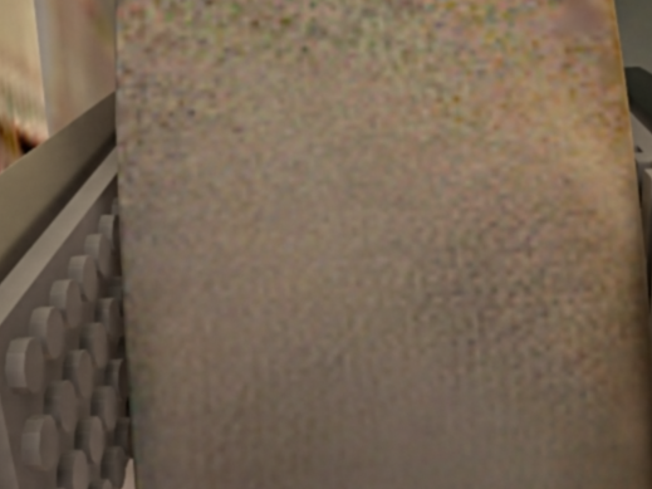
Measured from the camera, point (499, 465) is 7 centimeters away.
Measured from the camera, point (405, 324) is 7 centimeters away.
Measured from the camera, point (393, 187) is 7 centimeters away.
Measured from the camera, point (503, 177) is 7 centimeters away.
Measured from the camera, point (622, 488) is 7 centimeters away.
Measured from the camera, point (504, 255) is 7 centimeters away.
